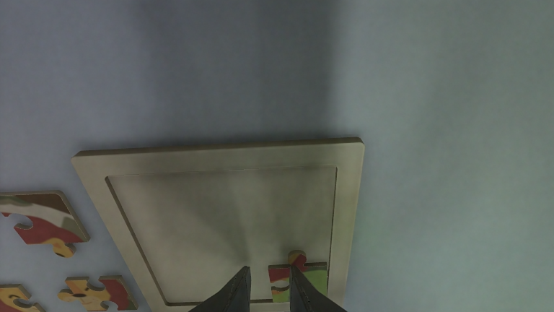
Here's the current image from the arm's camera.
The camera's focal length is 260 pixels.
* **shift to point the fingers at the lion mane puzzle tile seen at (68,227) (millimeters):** left 91 / up 17
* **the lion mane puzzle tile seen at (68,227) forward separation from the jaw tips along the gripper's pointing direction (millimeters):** 6
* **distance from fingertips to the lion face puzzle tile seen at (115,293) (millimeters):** 93
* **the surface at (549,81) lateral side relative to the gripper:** right
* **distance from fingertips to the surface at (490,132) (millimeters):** 105
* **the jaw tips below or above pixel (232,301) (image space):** above
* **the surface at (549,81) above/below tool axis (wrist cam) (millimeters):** up 81
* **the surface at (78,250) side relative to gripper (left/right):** left
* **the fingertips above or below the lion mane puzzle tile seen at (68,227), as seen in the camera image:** below
